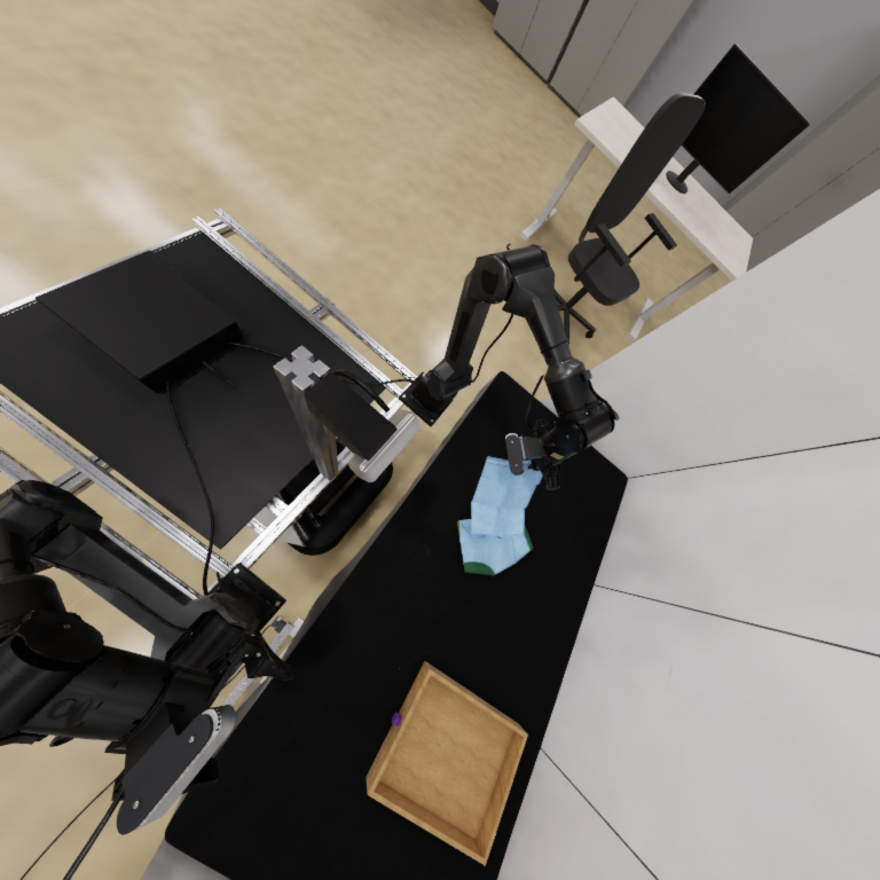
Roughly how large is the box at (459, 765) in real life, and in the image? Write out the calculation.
Physical size ≈ 28.5 cm
Opposite edges: (391, 725), (508, 795)
Size in the image = √((508 - 391)² + (795 - 725)²) = 136 px
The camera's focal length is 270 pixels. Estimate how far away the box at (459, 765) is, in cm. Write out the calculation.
Depth = focal length · physical size / size in the image = 270 · 28.5 / 136 = 56.6 cm
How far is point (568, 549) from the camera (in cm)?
81.9
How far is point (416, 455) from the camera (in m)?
1.51
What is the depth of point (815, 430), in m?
0.58
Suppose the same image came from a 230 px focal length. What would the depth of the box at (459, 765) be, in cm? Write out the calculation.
Depth = focal length · physical size / size in the image = 230 · 28.5 / 136 = 48.2 cm
